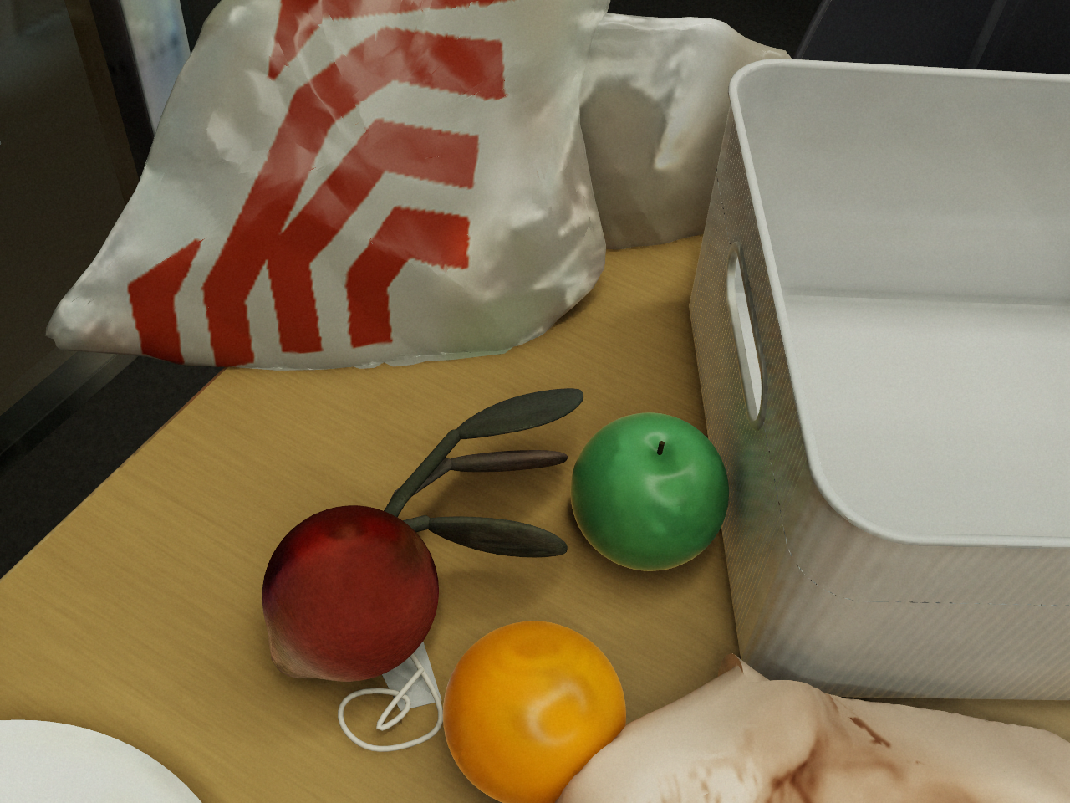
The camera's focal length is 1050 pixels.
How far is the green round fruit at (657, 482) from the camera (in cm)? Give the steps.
Actual size: about 7.6 cm
Opposite edges: (593, 547), (705, 435)
Size in pixels = sqrt((705 - 593)^2 + (547 - 435)^2) = 158 px
Depth = focal length * actual size / size in pixels = 1050 * 7.6 / 158 = 50.5 cm
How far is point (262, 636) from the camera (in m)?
0.503
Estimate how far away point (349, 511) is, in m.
0.470
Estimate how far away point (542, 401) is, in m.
0.527
